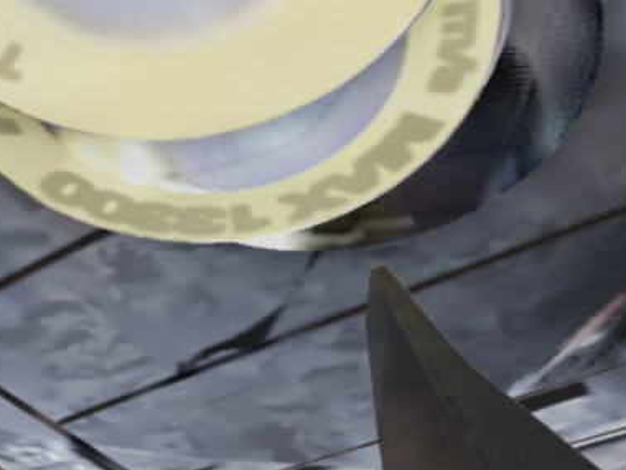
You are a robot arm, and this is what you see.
point (177, 127) depth (from camera) = 17cm
point (541, 119) camera distance = 21cm
farther from viewpoint point (427, 360) vs point (43, 131) = point (43, 131)
point (493, 165) depth estimate = 22cm
point (430, 416) depth estimate = 14cm
Distance (point (43, 131), point (427, 360)) = 9cm
